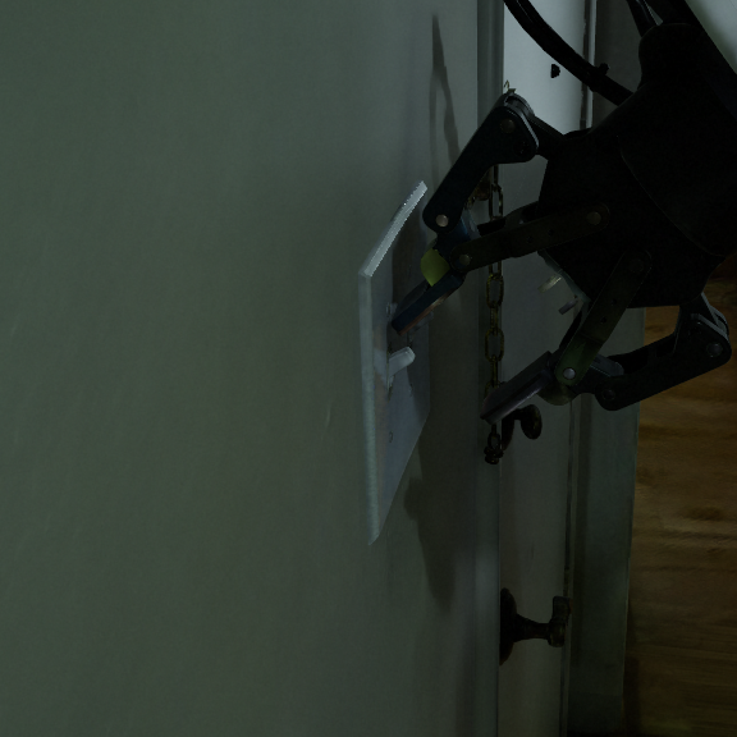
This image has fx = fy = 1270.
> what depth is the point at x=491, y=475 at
88.2 cm
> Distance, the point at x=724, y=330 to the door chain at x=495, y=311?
29.3 cm
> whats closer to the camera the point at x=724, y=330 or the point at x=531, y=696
the point at x=724, y=330
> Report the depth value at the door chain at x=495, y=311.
80.2 cm
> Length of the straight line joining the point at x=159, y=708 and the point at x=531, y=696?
127.0 cm
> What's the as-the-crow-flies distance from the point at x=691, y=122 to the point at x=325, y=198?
13.6 cm
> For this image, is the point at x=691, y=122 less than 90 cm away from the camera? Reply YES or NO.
YES
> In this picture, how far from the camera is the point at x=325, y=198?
44.1 cm
